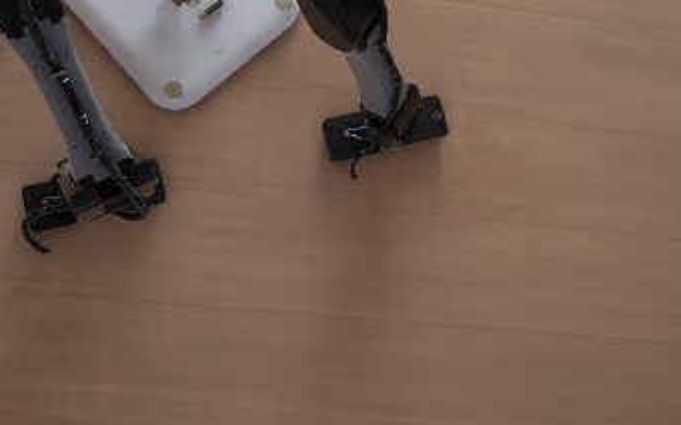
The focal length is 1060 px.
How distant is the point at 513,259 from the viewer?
1730mm

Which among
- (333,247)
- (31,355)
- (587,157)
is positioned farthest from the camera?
(587,157)

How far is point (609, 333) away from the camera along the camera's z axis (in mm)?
1750

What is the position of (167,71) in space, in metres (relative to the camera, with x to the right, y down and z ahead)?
(-0.263, -0.215, 1.625)

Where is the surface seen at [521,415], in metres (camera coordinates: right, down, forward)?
(0.291, 0.326, 1.702)

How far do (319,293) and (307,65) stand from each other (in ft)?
1.191

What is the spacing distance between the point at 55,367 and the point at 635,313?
0.931 m

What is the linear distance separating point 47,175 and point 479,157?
680mm

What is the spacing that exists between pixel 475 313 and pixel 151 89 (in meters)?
0.619

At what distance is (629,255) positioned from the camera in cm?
177.4

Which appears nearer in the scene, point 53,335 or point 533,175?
point 53,335

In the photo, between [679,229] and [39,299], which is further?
[679,229]

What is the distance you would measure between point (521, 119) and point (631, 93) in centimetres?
21.1

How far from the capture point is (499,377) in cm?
170.2

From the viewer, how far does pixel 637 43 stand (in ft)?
5.978

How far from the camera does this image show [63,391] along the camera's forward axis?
1.563 meters

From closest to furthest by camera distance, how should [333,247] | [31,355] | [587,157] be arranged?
1. [31,355]
2. [333,247]
3. [587,157]

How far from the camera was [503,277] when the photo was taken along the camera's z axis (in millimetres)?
1723

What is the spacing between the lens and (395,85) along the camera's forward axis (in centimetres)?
147.5

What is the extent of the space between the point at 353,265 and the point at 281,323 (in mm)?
145

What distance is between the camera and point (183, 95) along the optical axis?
1626 mm

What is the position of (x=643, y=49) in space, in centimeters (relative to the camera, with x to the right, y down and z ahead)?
(52.7, -28.3, 182.3)

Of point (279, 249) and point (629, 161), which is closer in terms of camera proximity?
point (279, 249)
